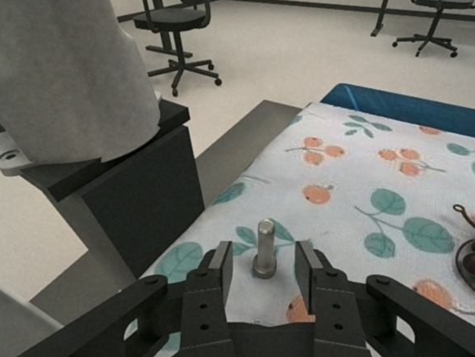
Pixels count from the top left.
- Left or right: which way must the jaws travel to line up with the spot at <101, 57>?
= left
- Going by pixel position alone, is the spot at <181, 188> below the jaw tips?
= no
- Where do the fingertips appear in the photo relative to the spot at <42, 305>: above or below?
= above
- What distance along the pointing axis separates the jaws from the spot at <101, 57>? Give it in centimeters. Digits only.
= 8.6
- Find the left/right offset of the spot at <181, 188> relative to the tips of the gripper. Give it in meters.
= left 0.109
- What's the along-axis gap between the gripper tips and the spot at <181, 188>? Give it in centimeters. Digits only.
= 20.8
